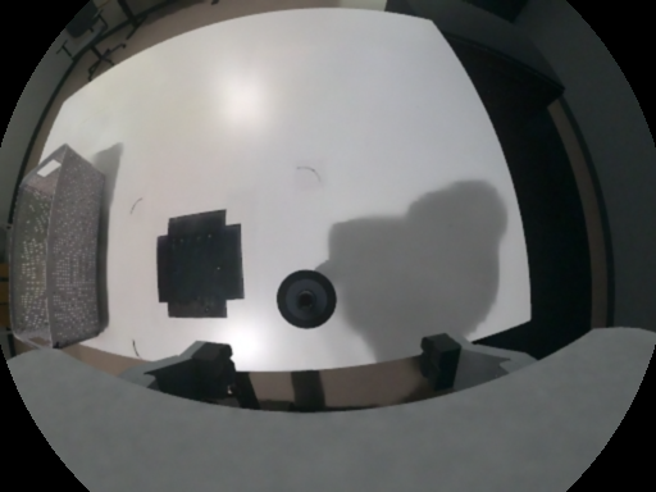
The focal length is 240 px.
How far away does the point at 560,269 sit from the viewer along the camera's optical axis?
110.1cm

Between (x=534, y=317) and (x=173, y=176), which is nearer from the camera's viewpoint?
(x=173, y=176)

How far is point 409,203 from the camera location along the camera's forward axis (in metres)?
0.322

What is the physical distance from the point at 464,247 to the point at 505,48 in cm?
96.4

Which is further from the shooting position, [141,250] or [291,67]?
[291,67]

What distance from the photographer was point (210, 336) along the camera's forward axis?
285mm

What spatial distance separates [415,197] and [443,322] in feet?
0.608

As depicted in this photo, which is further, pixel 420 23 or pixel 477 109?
pixel 420 23

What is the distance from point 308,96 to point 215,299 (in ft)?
1.151

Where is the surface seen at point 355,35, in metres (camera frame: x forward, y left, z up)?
(0.379, -0.062, 0.474)

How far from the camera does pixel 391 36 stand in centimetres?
38.4

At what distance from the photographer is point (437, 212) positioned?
1.055 feet

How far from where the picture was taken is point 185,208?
1.015ft

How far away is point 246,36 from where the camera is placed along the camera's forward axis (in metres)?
0.372

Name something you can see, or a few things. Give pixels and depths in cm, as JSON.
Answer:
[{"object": "grey container", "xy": [72, 190], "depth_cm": 22.2}, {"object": "black cylinder", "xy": [306, 299], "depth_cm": 12.6}]

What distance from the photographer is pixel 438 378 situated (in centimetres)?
6.9

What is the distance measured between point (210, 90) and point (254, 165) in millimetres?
215

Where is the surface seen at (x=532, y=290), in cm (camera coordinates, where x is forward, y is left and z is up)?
(107.3, -128.5, -27.8)
